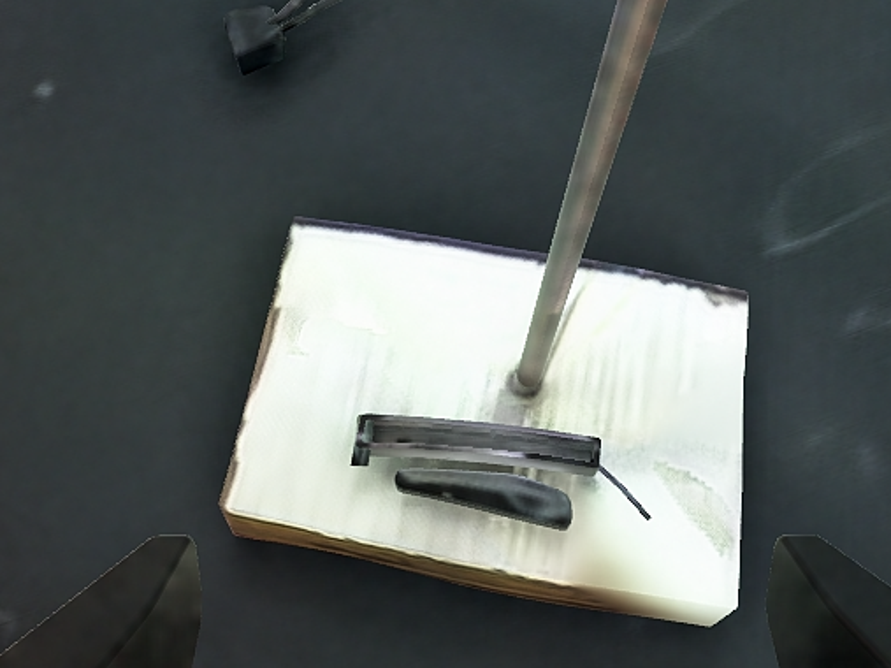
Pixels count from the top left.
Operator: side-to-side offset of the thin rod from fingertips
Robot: 1.7 cm to the right
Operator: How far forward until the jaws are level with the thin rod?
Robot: approximately 2.2 cm
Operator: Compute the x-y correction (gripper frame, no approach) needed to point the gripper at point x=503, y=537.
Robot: 0.6 cm to the right / 4.7 cm down
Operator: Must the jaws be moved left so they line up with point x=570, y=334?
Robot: no
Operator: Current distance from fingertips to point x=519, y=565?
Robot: approximately 8.4 cm
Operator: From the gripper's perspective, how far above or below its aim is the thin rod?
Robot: 5.5 cm up
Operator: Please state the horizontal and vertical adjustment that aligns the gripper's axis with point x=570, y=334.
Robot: 2.1 cm to the right / 2.1 cm down
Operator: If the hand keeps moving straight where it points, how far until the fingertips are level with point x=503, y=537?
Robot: approximately 7.0 cm
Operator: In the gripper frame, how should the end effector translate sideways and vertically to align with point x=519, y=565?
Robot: 0.9 cm to the right / 5.1 cm down
